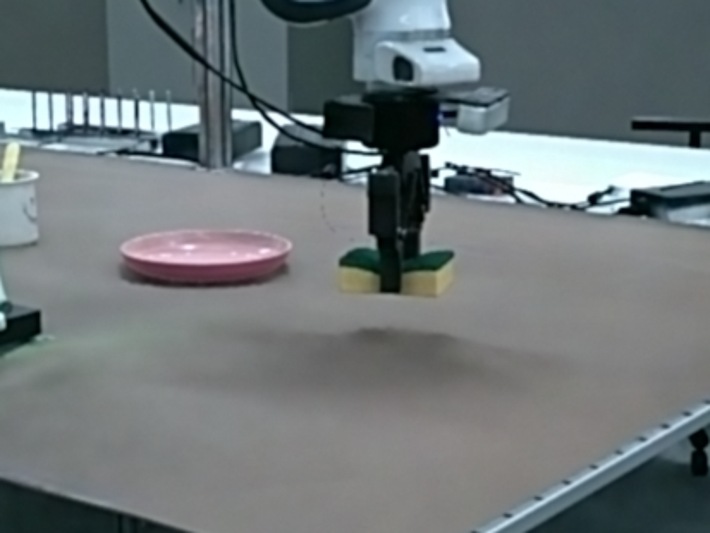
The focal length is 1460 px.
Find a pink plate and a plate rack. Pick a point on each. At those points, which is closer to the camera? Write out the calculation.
Pink plate: pixel (215, 246), depth ≈ 179.3 cm
Plate rack: pixel (116, 140), depth ≈ 279.4 cm
Comparison: 179.3 < 279.4
Closer to the camera: pink plate
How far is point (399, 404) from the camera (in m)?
1.200
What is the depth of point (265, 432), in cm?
113.4
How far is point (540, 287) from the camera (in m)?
1.605
